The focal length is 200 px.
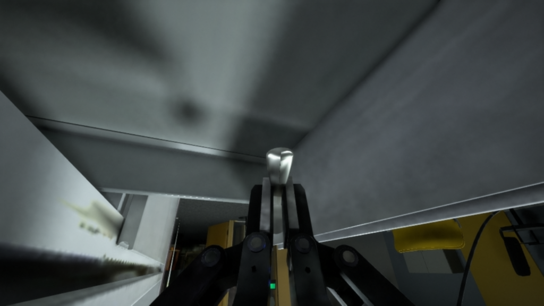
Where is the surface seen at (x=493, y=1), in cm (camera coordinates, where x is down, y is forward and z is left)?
(-8.0, 10.4, -11.8)

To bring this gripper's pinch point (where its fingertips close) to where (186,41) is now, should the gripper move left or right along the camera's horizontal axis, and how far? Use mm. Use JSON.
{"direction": "left", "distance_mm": 68}

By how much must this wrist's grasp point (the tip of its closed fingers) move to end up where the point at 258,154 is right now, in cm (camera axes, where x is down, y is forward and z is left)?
(-1.9, 17.5, 2.4)

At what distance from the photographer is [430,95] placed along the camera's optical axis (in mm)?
125

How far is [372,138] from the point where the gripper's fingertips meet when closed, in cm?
9.2

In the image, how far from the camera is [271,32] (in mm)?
145

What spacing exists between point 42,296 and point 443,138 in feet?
0.850

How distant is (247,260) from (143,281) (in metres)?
0.410

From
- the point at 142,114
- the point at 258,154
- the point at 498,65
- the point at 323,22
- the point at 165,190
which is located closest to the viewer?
the point at 498,65

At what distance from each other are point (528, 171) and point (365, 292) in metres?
0.087

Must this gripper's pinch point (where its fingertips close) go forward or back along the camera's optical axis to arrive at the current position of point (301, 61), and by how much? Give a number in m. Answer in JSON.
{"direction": "forward", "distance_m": 0.037}

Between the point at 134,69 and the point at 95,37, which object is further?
the point at 134,69

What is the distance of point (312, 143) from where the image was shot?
0.245 meters

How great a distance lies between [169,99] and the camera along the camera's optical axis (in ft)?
0.650

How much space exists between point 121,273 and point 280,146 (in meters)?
0.310

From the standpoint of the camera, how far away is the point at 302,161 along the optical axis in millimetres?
261

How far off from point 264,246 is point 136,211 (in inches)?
10.00

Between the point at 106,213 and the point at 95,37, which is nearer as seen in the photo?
the point at 95,37

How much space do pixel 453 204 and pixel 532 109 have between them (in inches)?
2.26

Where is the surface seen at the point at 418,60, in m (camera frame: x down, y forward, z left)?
(-0.065, 0.137, -0.102)

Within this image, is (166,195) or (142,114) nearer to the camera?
(142,114)

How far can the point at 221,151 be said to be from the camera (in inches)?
11.44

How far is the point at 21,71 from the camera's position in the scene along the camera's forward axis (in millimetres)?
166

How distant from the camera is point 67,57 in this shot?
15.7cm

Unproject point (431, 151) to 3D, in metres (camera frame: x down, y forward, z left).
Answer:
(-0.001, 0.119, -0.097)

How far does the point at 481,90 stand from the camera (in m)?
0.102

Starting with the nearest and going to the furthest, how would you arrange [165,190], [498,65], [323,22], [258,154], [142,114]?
1. [498,65]
2. [323,22]
3. [142,114]
4. [165,190]
5. [258,154]
